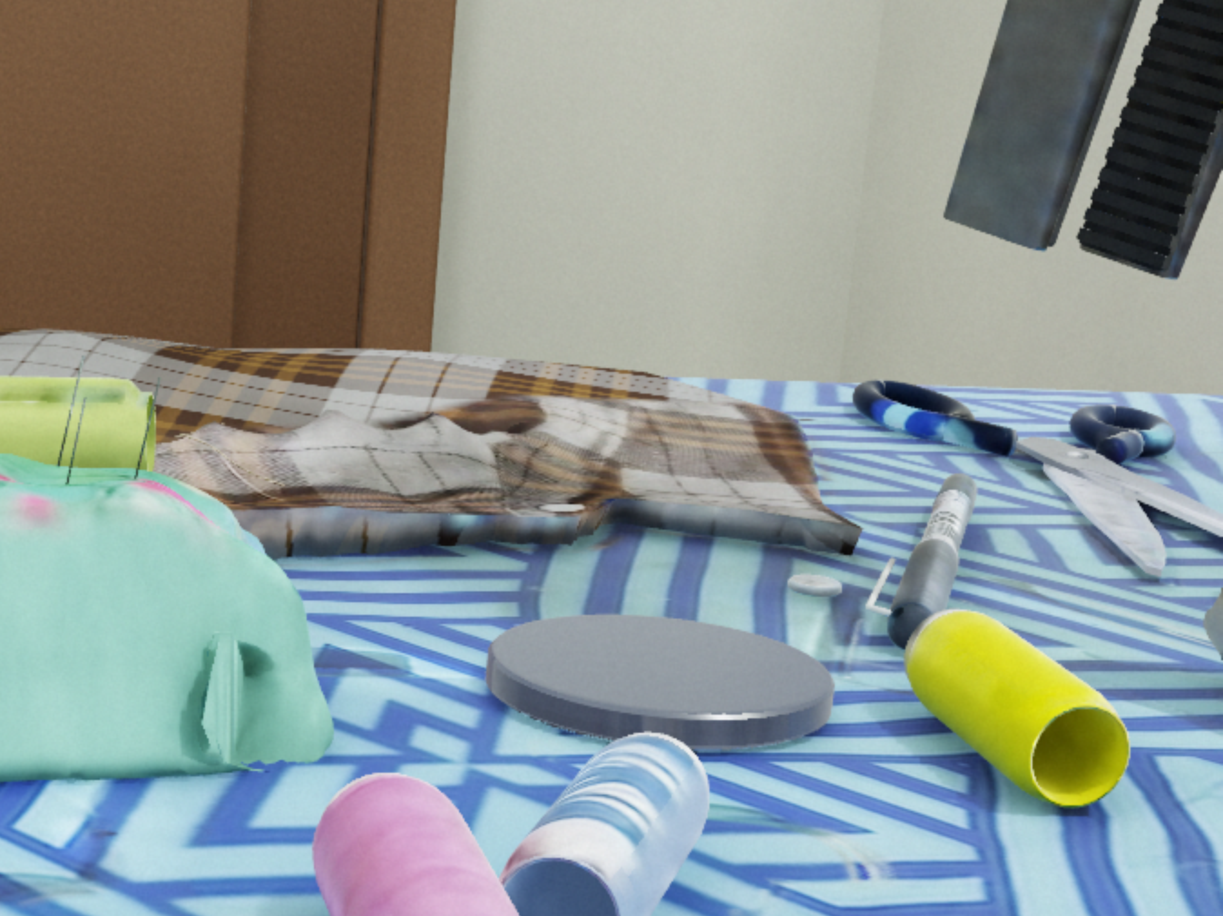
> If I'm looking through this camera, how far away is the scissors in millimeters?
654 millimetres.
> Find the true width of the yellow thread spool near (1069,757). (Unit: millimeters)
20 millimetres.
